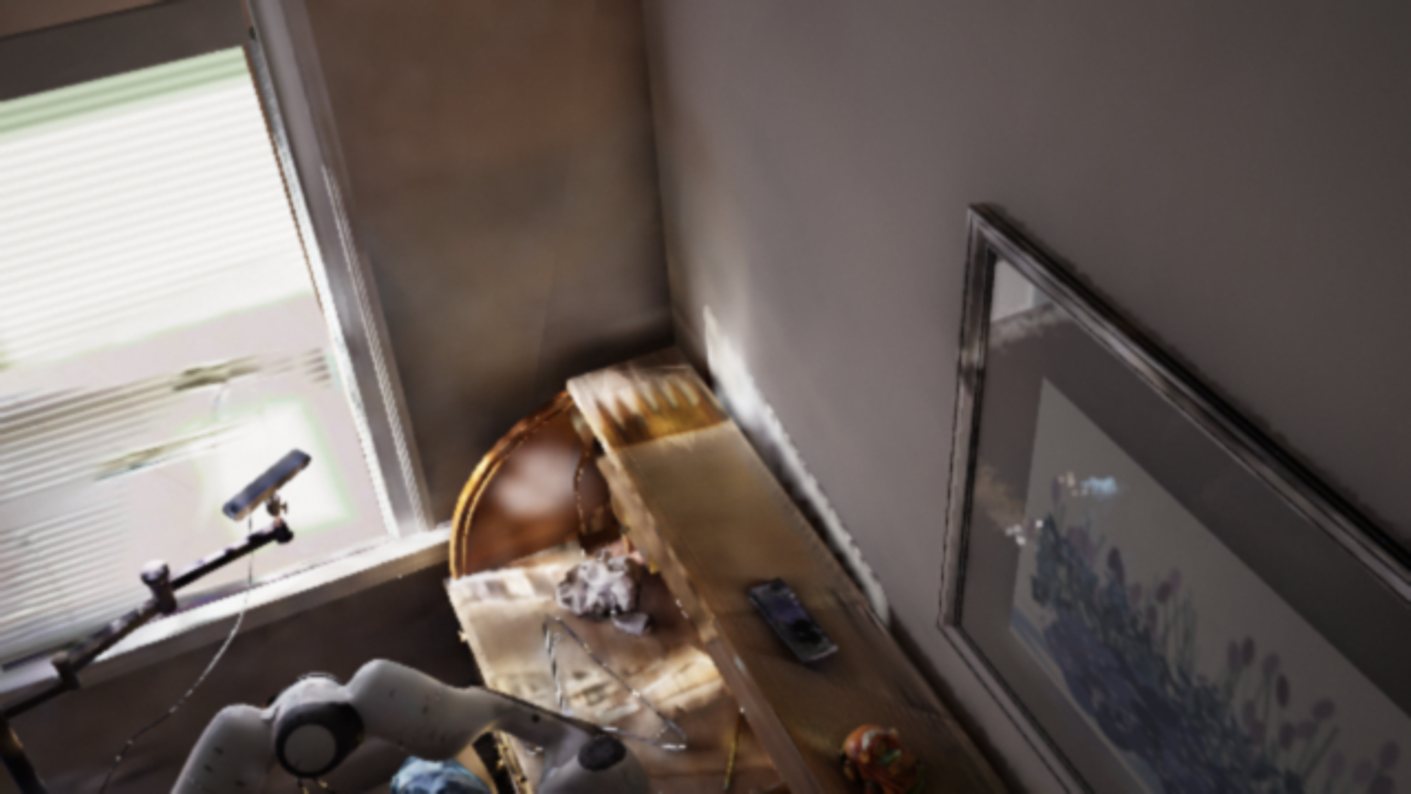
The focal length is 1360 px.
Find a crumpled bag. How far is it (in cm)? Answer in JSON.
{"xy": [596, 589], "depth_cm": 271.6}
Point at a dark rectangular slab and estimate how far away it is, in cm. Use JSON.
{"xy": [785, 612], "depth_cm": 216.8}
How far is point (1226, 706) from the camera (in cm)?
139.4
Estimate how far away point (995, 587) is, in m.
1.806
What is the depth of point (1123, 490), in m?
1.446
